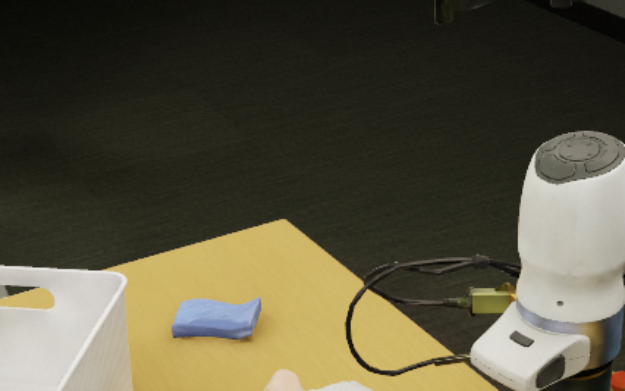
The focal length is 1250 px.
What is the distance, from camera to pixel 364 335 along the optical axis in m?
1.551

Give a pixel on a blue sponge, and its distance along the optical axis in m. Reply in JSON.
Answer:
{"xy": [209, 310], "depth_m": 1.591}

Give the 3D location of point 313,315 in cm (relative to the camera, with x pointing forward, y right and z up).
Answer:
(160.2, 0.1, -15.4)

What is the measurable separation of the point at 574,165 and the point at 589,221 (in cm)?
4.3

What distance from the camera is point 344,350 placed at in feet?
4.994

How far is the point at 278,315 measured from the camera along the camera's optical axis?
1.607m

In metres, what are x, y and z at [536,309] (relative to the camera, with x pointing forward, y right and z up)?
(0.988, 0.178, -0.090)

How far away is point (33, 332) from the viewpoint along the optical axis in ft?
4.733

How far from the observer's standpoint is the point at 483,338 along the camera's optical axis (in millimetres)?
1004

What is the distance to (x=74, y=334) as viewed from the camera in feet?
4.692

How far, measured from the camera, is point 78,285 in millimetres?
1401

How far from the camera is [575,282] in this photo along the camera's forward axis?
0.962 metres

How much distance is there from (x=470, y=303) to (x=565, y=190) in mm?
201
